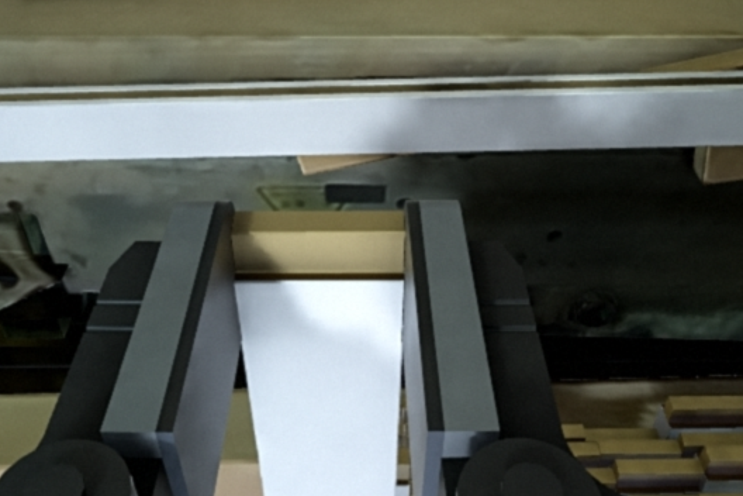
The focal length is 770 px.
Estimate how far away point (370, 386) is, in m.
0.114
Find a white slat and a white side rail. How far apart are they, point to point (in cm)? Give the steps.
White slat: pixel (345, 478), depth ≈ 12.9 cm
White side rail: pixel (740, 121), depth ≈ 27.2 cm
Difference in the image plane ≈ 15.6 cm
Depth difference = 27.2 - 12.9 = 14.3 cm
Straight-line distance = √(difference in the image plane² + depth difference²) = √(15.6² + 14.3²) = 21.2 cm
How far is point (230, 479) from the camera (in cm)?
26.4
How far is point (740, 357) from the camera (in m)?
0.457
